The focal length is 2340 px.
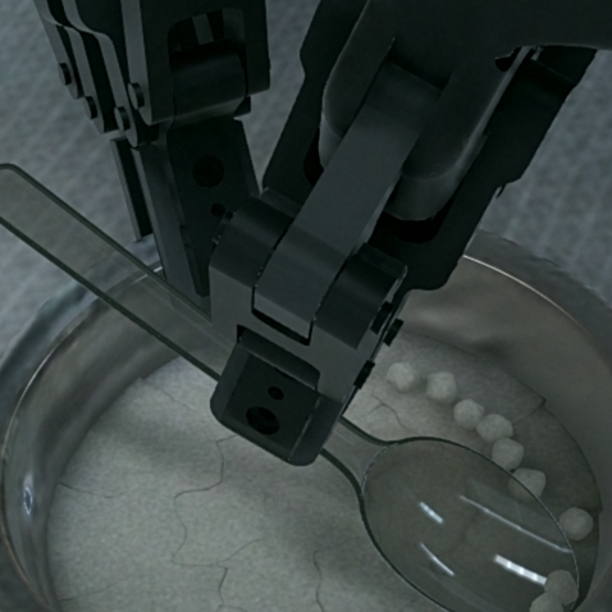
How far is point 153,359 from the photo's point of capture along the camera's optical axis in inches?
19.13

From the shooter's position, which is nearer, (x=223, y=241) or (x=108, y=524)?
(x=223, y=241)

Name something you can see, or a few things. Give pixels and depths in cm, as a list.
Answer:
- steel bowl (62, 382): 46.7 cm

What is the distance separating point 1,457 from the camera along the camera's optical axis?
0.44 metres

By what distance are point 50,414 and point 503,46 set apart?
0.17 meters

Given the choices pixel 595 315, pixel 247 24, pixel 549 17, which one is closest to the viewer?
pixel 549 17

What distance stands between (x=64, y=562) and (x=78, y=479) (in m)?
0.02

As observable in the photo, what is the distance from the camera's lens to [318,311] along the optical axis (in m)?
0.33

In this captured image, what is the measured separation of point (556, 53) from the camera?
0.37m

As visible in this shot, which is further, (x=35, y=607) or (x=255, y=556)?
(x=255, y=556)

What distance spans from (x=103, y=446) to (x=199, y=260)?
0.04m

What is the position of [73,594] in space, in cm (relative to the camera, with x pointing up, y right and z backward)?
(-5.5, -4.4, -44.4)

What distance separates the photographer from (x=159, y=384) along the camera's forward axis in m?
0.48

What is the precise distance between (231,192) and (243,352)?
0.194 feet

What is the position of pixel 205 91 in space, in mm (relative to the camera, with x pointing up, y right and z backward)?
(40, -19, -441)

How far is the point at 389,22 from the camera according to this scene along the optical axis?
323mm

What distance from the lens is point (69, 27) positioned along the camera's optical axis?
1.565ft

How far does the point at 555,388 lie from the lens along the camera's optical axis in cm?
47.4
